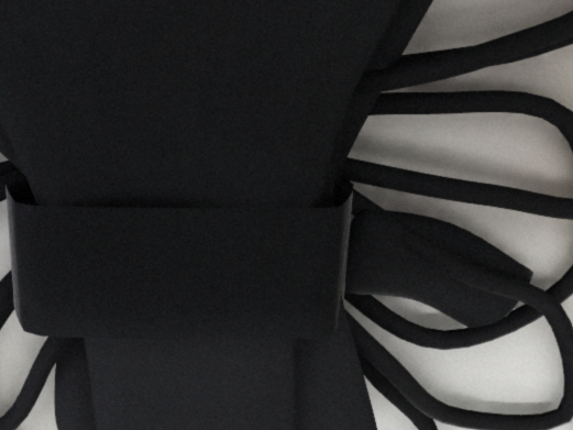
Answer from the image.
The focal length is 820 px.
Query: Which lies at the greater depth: the spot at column 153, row 356 or the spot at column 525, row 388? Reply in plain English.
Result: The spot at column 525, row 388 is the farther one.
Query: Estimate how far from the lens the spot at column 150, row 9 is. Report lengths in inches. Reply in plain English.
Result: It's about 6.2 inches away.
Query: Of the spot at column 23, row 176 and the spot at column 485, row 387, which lies nearer to the camera? Reply in plain English.
Result: The spot at column 23, row 176 is nearer the lens.
Query: i need the depth for the spot at column 242, row 382
Report lengths in inches. Reply in plain English.
Result: Maybe 7.3 inches.
